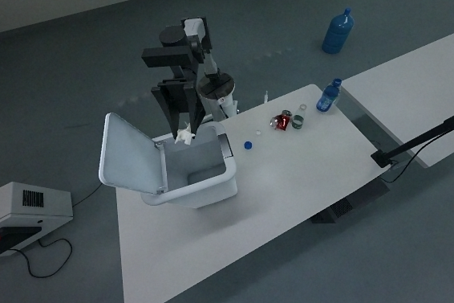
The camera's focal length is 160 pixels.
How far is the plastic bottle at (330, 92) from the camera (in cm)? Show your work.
Actual size: about 20.1 cm
Edges: (320, 113), (338, 78)
Size in pixels = sqrt((338 - 320)^2 + (113 - 78)^2) = 39 px
Distance from the camera = focal length * actual size / size in pixels = 160 * 20.1 / 39 = 82.5 cm
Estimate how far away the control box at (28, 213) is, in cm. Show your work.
Actual size: about 64.3 cm
Edges: (27, 266), (30, 184)
Size in pixels = sqrt((30 - 27)^2 + (266 - 184)^2) = 82 px
Distance from the camera = focal length * actual size / size in pixels = 160 * 64.3 / 82 = 125.5 cm
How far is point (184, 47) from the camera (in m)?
0.32
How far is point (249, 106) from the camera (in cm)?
190.5
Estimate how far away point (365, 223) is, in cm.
129.3
